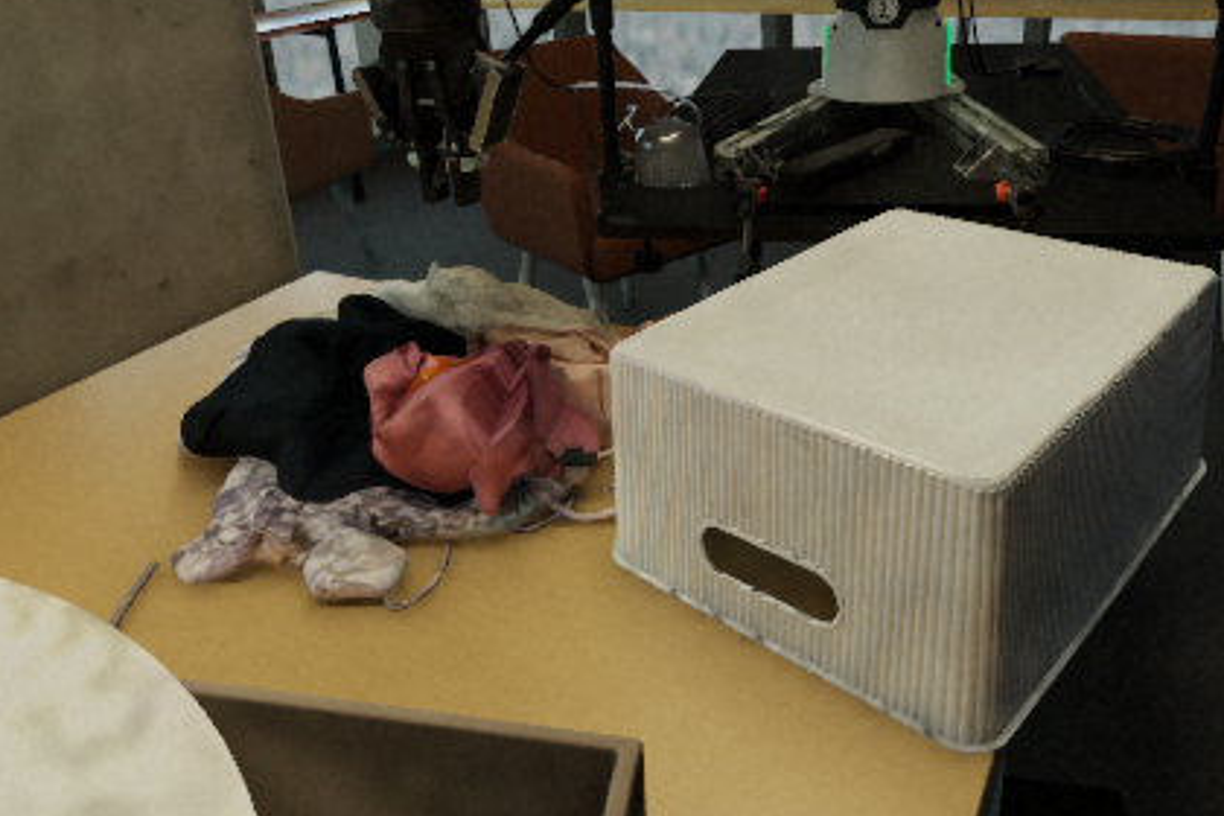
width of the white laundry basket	344 millimetres
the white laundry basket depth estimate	622 millimetres
